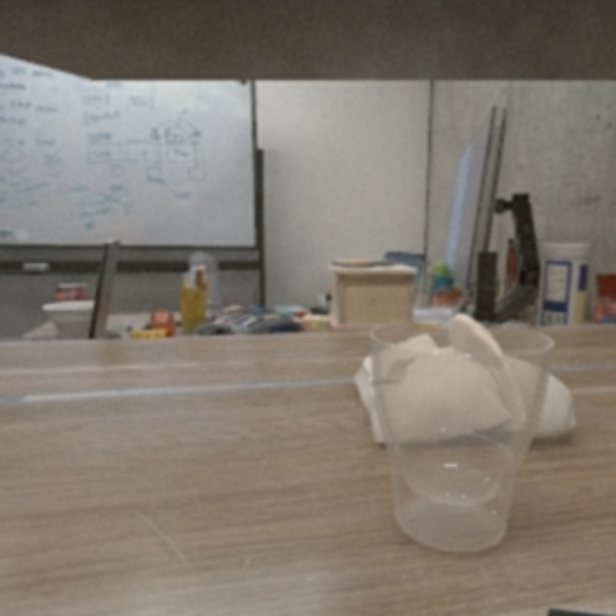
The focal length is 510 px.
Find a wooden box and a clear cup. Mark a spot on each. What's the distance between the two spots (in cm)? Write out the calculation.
Wooden box: at (355, 302), depth: about 91.7 cm
Clear cup: at (431, 402), depth: about 23.4 cm
Offset across the image: about 6.9 cm
Depth offset = 91.7 - 23.4 = 68.3 cm
Distance = sqrt(offset across the image^2 + depth offset^2) = sqrt(6.9^2 + 68.3^2) = 68.6 cm
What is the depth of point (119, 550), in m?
0.260
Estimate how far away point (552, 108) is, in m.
1.611
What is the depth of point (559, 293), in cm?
124.2
